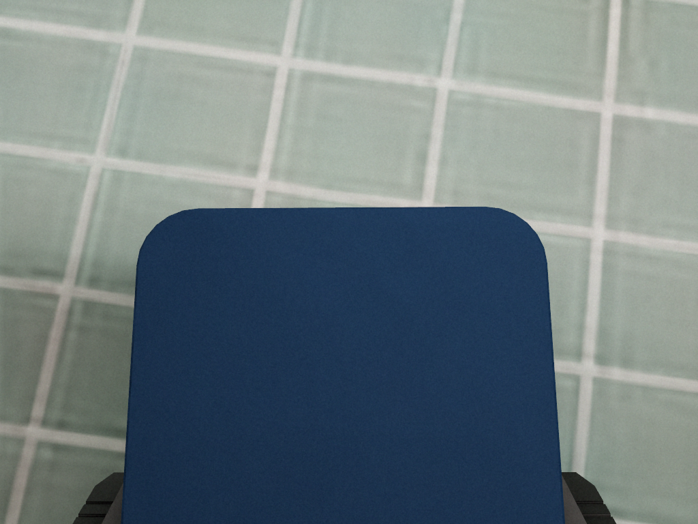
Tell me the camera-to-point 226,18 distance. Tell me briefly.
From the viewpoint of this photo, point 226,18 is 252 mm away.
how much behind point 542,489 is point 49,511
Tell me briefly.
Point 49,511 is farther from the camera than point 542,489 by 100 mm.
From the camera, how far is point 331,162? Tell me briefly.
From the lens, point 331,162 is about 240 mm away.
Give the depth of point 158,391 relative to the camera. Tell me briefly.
The distance between the lens and point 158,391 is 120 mm.
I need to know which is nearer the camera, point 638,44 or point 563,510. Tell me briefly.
Between point 638,44 and point 563,510, the one closer to the camera is point 563,510.
